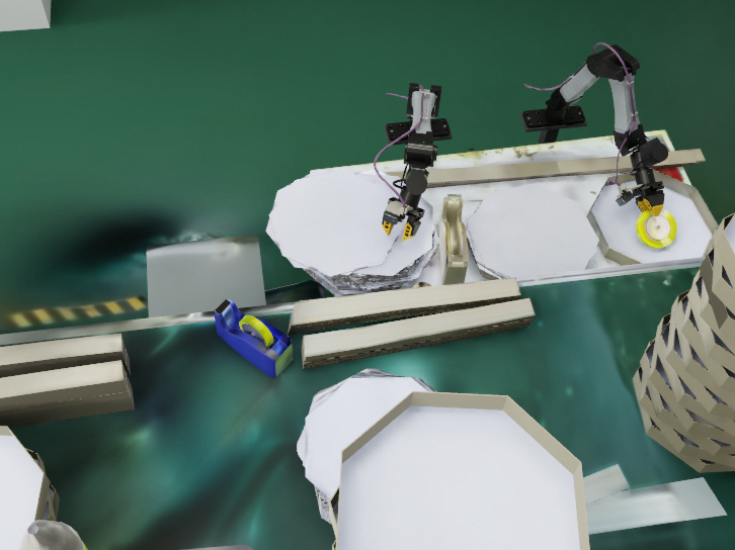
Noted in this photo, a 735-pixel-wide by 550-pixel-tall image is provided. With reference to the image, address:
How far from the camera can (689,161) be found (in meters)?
2.996

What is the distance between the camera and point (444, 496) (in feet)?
4.710

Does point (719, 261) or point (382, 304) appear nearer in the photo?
point (719, 261)

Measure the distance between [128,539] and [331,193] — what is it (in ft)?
3.674

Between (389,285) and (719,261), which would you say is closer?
(719,261)

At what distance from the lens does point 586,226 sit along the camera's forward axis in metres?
2.781

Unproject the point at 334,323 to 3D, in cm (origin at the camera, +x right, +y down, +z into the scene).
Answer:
(-8.5, 12.4, 241.2)

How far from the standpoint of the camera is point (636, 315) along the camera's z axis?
8.208ft

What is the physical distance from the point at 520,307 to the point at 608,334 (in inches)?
10.06

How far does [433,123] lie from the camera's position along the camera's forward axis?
3.065 metres

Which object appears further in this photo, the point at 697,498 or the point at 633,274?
the point at 633,274

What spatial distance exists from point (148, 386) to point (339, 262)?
2.029 feet

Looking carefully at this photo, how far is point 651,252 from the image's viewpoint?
9.238ft

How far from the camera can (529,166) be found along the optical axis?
2953 millimetres

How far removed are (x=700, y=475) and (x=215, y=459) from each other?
1163 millimetres

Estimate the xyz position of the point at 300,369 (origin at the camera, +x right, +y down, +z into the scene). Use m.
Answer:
(-0.170, 0.239, 2.372)

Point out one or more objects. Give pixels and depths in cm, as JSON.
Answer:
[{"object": "offcuts", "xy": [602, 509], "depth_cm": 219.6}, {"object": "yellow tape roll", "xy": [659, 225], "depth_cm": 280.7}, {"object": "long beige strip", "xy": [570, 168], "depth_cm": 295.9}, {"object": "blue tape dispenser", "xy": [258, 334], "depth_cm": 231.2}]

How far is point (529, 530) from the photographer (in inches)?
55.57
